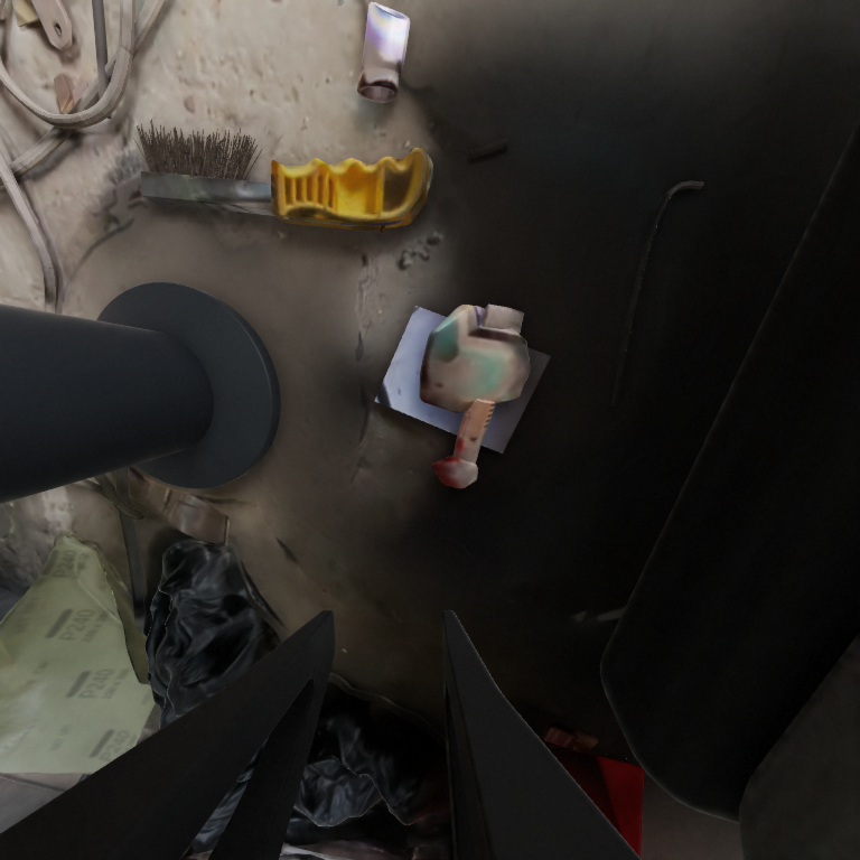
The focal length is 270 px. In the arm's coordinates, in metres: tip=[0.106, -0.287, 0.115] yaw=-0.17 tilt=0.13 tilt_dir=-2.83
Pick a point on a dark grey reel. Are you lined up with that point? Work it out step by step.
Dark grey reel: pixel (72, 380)
Where the gripper would land: (434, 467)
Offset right in the image ~ -0.156 m
Offset up in the image ~ 0.071 m
Image right, in the arm's axes = (cos(yaw), sin(yaw)) = (cos(-0.17), sin(-0.17)) = (0.986, -0.169)
Image up, in the arm's axes = (-sin(yaw), cos(yaw)) = (0.169, 0.986)
Move = offset right * image right + offset up * image up = -0.156 * (0.986, -0.169) + 0.071 * (0.169, 0.986) = (-0.142, 0.096) m
Goal = tip + move = (0.106, -0.287) + (-0.142, 0.096) = (-0.036, -0.191) m
Distance to move = sqrt((-0.142)**2 + 0.096**2) = 0.171 m
Lined up (within 0.02 m)? 0.171 >= 0.02, so no
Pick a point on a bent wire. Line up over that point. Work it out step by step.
Bent wire: pixel (629, 320)
Where the gripper would land: (434, 467)
Offset right in the image ~ 0.126 m
Offset up in the image ~ 0.106 m
Image right, in the arm's axes = (cos(yaw), sin(yaw)) = (cos(-0.17), sin(-0.17)) = (0.986, -0.169)
Image up, in the arm's axes = (-sin(yaw), cos(yaw)) = (0.169, 0.986)
Move = offset right * image right + offset up * image up = 0.126 * (0.986, -0.169) + 0.106 * (0.169, 0.986) = (0.142, 0.083) m
Goal = tip + move = (0.106, -0.287) + (0.142, 0.083) = (0.248, -0.204) m
Distance to move = sqrt(0.142**2 + 0.083**2) = 0.164 m
Lined up already (within 0.02 m)? 0.164 >= 0.02, so no
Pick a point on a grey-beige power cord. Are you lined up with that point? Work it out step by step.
Grey-beige power cord: pixel (128, 40)
Where the gripper would land: (434, 467)
Offset right in the image ~ -0.195 m
Offset up in the image ~ 0.277 m
Image right, in the arm's axes = (cos(yaw), sin(yaw)) = (cos(-0.17), sin(-0.17)) = (0.986, -0.169)
Image up, in the arm's axes = (-sin(yaw), cos(yaw)) = (0.169, 0.986)
Move = offset right * image right + offset up * image up = -0.195 * (0.986, -0.169) + 0.277 * (0.169, 0.986) = (-0.145, 0.306) m
Goal = tip + move = (0.106, -0.287) + (-0.145, 0.306) = (-0.039, 0.019) m
Distance to move = sqrt((-0.145)**2 + 0.306**2) = 0.339 m
Lined up (within 0.02 m)? 0.339 >= 0.02, so no
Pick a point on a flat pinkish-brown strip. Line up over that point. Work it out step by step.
Flat pinkish-brown strip: pixel (55, 17)
Where the gripper would land: (434, 467)
Offset right in the image ~ -0.248 m
Offset up in the image ~ 0.297 m
Image right, in the arm's axes = (cos(yaw), sin(yaw)) = (cos(-0.17), sin(-0.17)) = (0.986, -0.169)
Image up, in the arm's axes = (-sin(yaw), cos(yaw)) = (0.169, 0.986)
Move = offset right * image right + offset up * image up = -0.248 * (0.986, -0.169) + 0.297 * (0.169, 0.986) = (-0.194, 0.335) m
Goal = tip + move = (0.106, -0.287) + (-0.194, 0.335) = (-0.088, 0.048) m
Distance to move = sqrt((-0.194)**2 + 0.335**2) = 0.387 m
Lined up already (within 0.02 m)? 0.387 >= 0.02, so no
